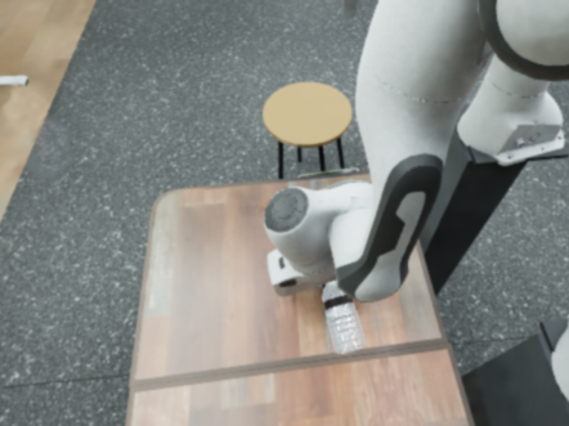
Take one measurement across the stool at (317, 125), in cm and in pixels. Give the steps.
Actual span ≈ 29.5 cm
Edge pixels: (270, 133), (351, 120)
Span in the image = sqrt((351 - 270)^2 + (133 - 120)^2) = 82 px
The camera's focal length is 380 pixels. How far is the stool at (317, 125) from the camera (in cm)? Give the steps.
Depth = focal length * actual span / span in the image = 380 * 29.5 / 82 = 136.7 cm
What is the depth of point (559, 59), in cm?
20.3
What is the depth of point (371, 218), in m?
0.423
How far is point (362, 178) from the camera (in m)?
0.930
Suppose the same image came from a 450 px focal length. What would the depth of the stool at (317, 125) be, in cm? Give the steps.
Depth = focal length * actual span / span in the image = 450 * 29.5 / 82 = 161.9 cm
